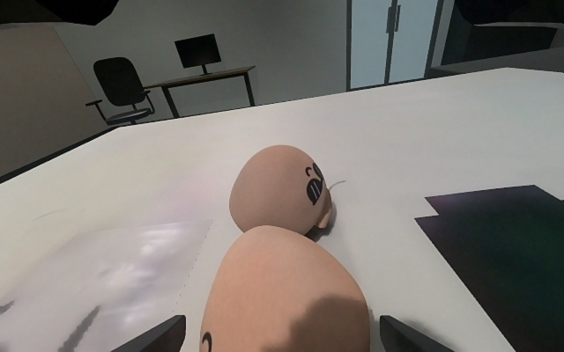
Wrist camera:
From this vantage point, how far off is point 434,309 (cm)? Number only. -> 13.0
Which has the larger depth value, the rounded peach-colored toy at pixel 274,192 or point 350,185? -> point 350,185
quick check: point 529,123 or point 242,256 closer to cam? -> point 242,256
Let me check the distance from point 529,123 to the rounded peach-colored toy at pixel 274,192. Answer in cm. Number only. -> 41.9
